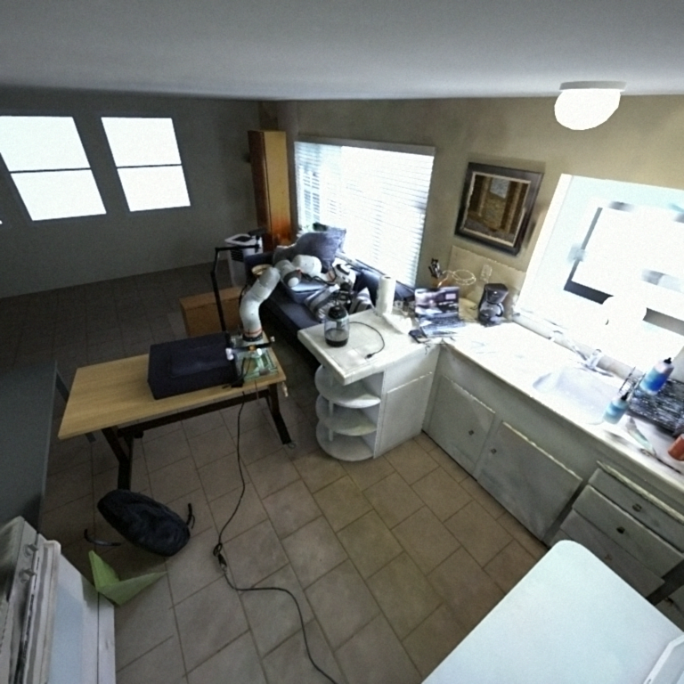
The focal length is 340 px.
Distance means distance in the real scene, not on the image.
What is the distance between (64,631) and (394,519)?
164.1 cm

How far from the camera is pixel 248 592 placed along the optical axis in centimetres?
182.2

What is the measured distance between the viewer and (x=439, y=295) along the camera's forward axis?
239.5cm

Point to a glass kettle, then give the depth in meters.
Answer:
(337, 330), 2.040 meters

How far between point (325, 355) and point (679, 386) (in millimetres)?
1864

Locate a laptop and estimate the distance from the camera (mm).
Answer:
(433, 304), 2401 mm

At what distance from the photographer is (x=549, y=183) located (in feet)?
6.527

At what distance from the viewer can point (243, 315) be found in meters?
2.043

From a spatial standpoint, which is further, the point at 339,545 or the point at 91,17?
the point at 339,545

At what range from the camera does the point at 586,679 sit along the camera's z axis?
1.043 meters

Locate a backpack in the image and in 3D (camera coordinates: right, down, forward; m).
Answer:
(126, 517), at (-1.067, 0.873, 1.682)

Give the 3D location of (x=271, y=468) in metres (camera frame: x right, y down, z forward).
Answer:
(-0.514, 0.915, 2.460)

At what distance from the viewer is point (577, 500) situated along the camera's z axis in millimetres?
1739

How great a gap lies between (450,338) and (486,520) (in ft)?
3.901

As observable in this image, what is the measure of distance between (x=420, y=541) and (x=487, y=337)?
134.7 cm

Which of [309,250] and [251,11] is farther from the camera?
[309,250]

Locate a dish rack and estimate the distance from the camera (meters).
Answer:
(670, 414), 1.677 meters

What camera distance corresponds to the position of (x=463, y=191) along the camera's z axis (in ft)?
8.044

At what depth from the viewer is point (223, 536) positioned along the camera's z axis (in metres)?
2.058

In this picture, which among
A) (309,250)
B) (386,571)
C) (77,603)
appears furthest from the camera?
(309,250)

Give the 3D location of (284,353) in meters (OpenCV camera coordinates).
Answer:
(-0.615, 0.119, 3.630)
